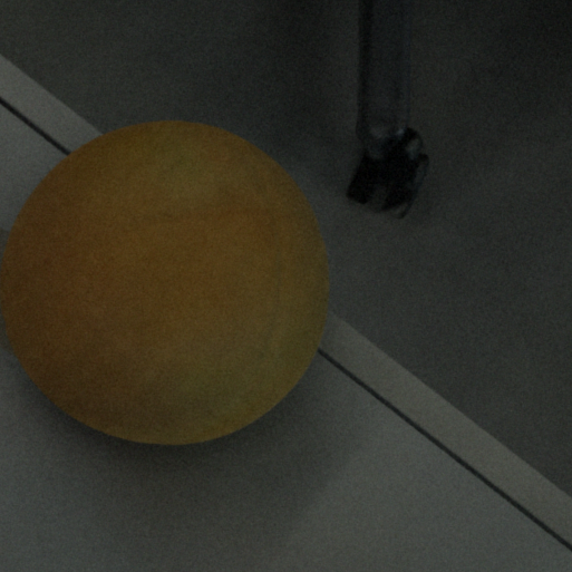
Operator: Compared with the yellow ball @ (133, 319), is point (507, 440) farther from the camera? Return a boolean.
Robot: True
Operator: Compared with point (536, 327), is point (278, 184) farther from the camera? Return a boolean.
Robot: False
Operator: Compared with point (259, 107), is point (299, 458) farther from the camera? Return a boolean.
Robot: False
